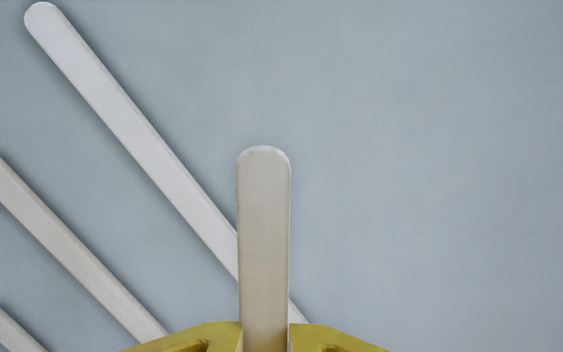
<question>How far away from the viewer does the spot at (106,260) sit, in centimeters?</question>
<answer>13.6 centimetres</answer>
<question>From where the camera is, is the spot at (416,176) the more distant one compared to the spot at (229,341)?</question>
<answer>yes</answer>
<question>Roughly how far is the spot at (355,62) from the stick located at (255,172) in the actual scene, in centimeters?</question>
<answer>4.3 centimetres</answer>
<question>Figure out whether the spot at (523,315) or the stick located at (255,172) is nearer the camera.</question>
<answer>the stick located at (255,172)</answer>
